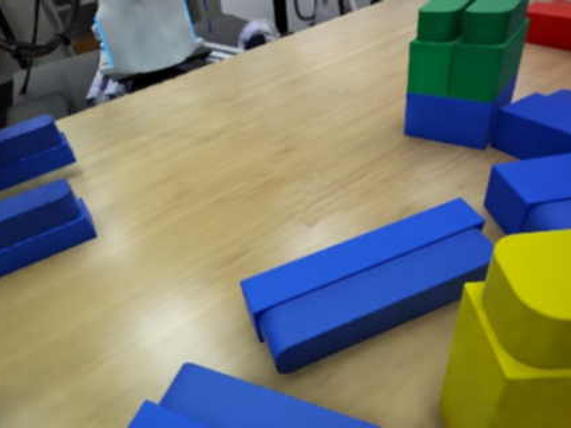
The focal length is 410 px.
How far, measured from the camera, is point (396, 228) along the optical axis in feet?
0.69

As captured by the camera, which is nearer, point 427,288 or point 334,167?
point 427,288

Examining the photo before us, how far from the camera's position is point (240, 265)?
252 millimetres

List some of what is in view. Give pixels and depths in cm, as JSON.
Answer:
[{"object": "long blue block", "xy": [47, 153], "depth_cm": 34.2}]

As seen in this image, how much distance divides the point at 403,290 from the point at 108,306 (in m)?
0.17

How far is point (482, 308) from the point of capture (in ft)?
0.39

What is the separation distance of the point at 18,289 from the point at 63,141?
14.8cm

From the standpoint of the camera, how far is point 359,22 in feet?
2.06

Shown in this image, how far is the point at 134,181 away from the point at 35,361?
173 millimetres

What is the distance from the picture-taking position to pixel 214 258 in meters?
0.26

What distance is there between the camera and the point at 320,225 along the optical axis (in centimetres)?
27.2

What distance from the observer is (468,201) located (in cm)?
27.2

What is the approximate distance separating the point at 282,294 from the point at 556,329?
114 mm

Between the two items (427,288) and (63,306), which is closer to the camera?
(427,288)

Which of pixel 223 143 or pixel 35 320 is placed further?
pixel 223 143

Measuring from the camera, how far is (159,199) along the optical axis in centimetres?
32.0

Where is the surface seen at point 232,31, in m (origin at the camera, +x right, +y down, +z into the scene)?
(-0.131, -0.445, 0.984)

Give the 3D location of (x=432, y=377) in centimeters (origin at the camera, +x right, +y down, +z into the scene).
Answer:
(6.5, 7.2, 18.3)
